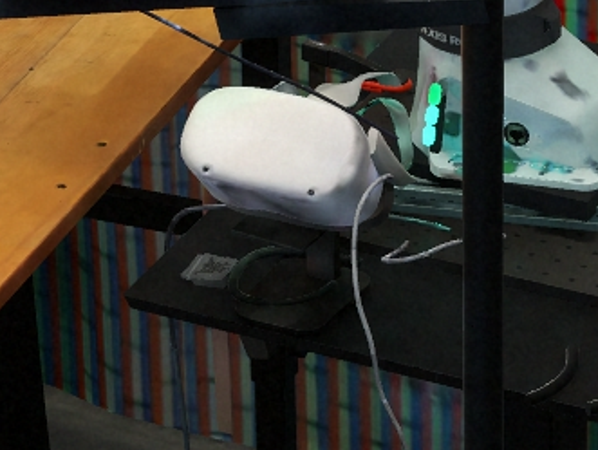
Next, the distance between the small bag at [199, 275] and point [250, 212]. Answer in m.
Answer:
Best guess: 0.14 meters.
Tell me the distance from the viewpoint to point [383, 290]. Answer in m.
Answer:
Estimated at 3.96 meters.
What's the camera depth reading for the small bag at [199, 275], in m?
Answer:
About 3.98 meters from the camera.
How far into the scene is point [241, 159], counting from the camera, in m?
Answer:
3.81 meters.
